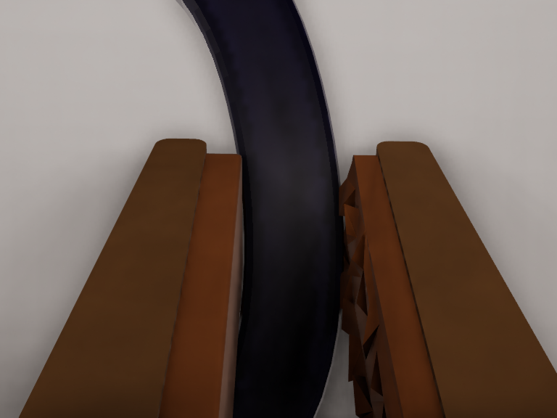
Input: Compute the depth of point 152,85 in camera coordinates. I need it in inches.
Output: 2.9 in
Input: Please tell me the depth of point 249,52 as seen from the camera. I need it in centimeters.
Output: 6.4 cm
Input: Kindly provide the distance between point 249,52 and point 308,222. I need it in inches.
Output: 0.6 in
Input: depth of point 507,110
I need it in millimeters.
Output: 73 mm
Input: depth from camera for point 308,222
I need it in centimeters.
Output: 6.3 cm
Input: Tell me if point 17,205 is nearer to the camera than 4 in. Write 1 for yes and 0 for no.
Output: 1
